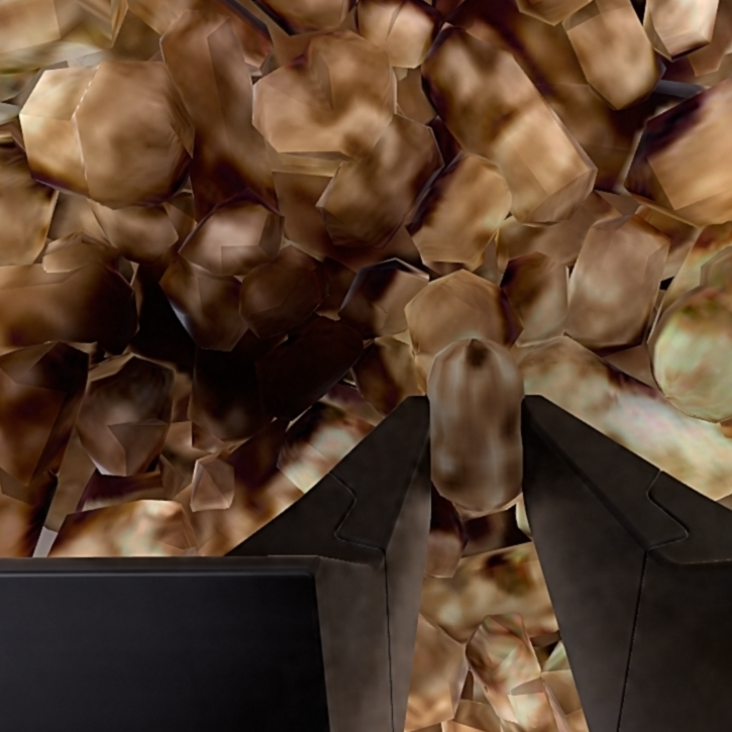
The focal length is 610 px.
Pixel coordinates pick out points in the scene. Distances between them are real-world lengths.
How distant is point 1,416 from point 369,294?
0.073 metres

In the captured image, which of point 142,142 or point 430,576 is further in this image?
point 430,576

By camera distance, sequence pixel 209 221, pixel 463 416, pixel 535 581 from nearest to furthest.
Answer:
pixel 463 416
pixel 209 221
pixel 535 581

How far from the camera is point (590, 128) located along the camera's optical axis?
0.451ft

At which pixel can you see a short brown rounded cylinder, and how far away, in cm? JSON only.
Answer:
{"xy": [483, 420], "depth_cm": 10.0}

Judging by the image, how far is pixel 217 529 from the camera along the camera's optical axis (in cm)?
14.0

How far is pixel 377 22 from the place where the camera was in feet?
0.482

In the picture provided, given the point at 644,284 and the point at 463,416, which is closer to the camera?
the point at 463,416

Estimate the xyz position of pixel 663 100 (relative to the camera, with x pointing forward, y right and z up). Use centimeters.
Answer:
(13.4, 7.0, 6.2)

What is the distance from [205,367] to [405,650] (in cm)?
8.6

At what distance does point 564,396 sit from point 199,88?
100 mm

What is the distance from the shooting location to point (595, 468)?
0.075 metres

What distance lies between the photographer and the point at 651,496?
0.068 m

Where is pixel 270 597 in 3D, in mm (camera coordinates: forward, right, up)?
(38, -6, -14)

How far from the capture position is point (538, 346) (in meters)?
0.139

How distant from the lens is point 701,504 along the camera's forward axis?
0.065m

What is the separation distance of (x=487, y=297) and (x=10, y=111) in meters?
0.123

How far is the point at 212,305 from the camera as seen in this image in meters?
0.130
